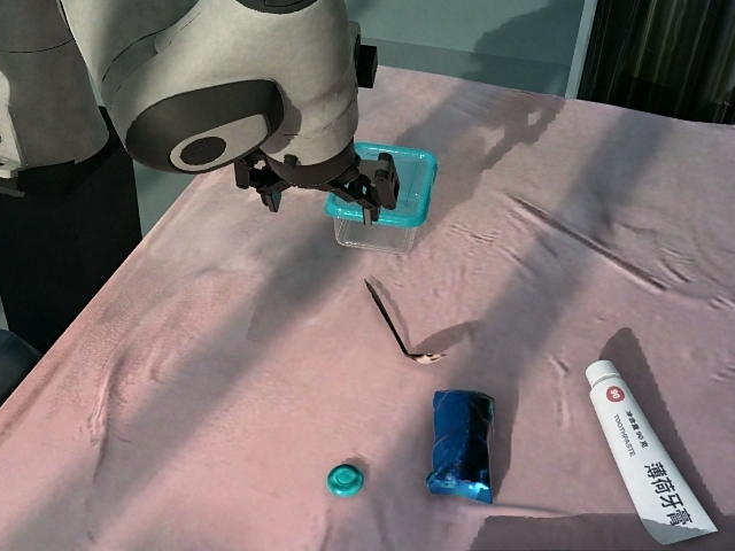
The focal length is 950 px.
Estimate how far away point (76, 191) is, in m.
1.116
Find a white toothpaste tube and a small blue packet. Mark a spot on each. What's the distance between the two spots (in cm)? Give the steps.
White toothpaste tube: at (633, 434), depth: about 81.4 cm
Small blue packet: at (463, 458), depth: about 77.6 cm
Difference in the image plane: about 15.1 cm
Depth difference = 81.4 - 77.6 = 3.8 cm
Total distance = sqrt(difference in the image plane^2 + depth difference^2) = sqrt(15.1^2 + 3.8^2) = 15.6 cm
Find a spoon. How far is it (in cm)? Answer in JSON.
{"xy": [424, 359], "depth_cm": 87.4}
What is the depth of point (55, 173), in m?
1.090
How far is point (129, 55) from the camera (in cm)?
62.4
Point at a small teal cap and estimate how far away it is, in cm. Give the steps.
Position in the image: (338, 480)
Edges: (327, 480), (364, 480)
Size in the image = 364 - 327 = 37 px
True size: about 3.0 cm
Depth = focal length * true size / size in the image = 950 * 3.0 / 37 = 77.0 cm
